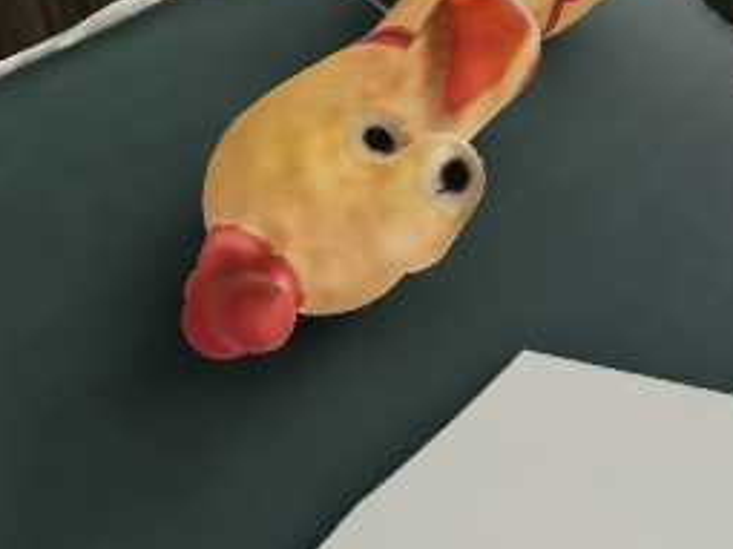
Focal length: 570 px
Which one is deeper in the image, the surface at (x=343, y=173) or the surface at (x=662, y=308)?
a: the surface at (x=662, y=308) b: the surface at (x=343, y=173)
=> a
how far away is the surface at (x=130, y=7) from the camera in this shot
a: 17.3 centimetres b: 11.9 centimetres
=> a
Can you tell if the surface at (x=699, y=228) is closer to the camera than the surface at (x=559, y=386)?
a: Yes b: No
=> b
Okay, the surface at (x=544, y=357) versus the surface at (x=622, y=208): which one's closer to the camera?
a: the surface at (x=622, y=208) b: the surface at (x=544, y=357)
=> b
